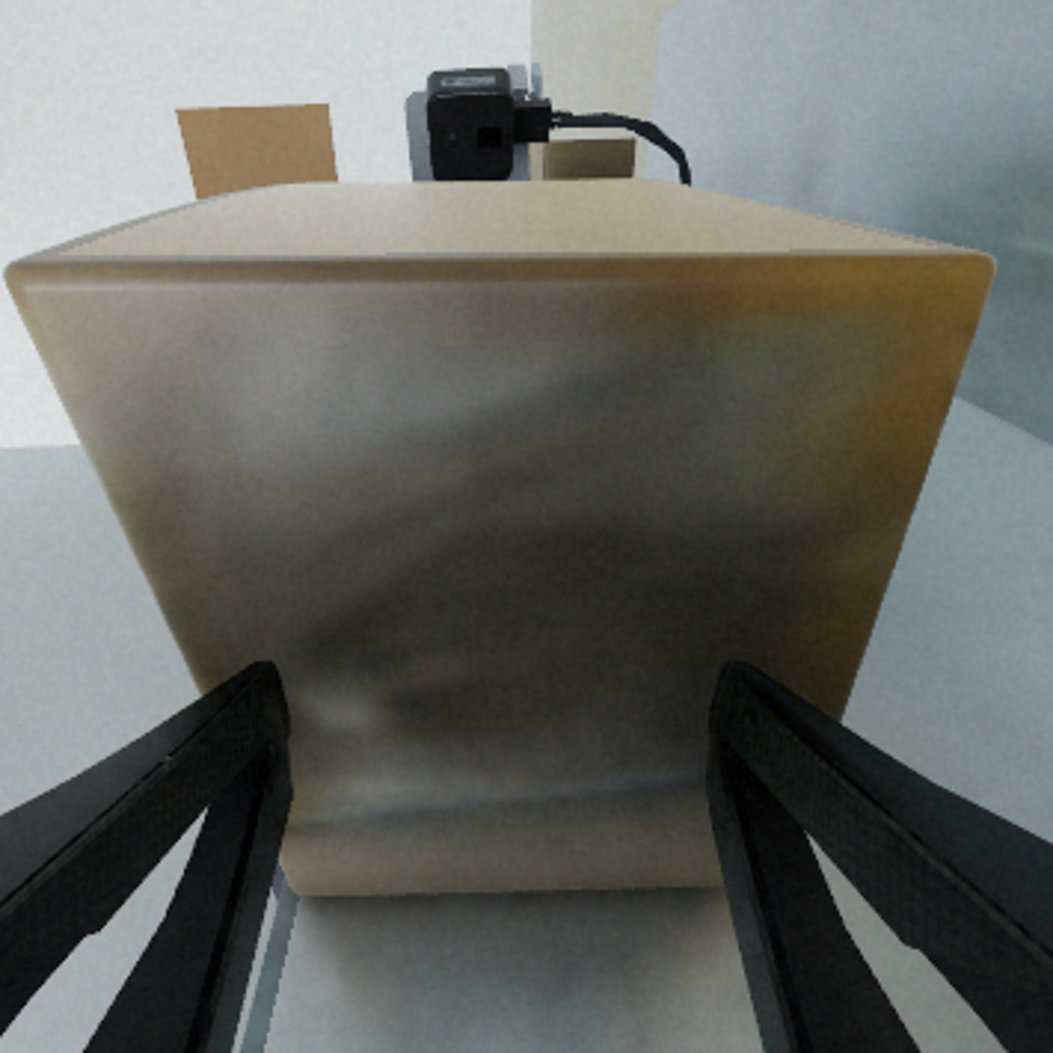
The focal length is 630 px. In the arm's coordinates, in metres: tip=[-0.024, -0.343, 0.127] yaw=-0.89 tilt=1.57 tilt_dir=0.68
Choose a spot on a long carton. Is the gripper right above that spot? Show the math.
Long carton: at (404, 401)
Spot straight below the gripper: (496, 941)
Gap right in the image ≈ -0.011 m
Gap up in the image ≈ 0.012 m
Image right, in the arm's axes = (cos(yaw), sin(yaw)) = (cos(-0.89), sin(-0.89)) = (0.629, -0.777)
Image up, in the arm's axes = (-sin(yaw), cos(yaw)) = (0.777, 0.629)
Move = gap right * image right + gap up * image up = -0.011 * (0.629, -0.777) + 0.012 * (0.777, 0.629) = (0.002, 0.016) m
Goal = tip + move = (-0.024, -0.343) + (0.002, 0.016) = (-0.022, -0.327) m
Length of the move = sqrt(0.002^2 + 0.016^2) = 0.016 m
Lined up (within 0.02 m)? 0.016 < 0.02, so yes
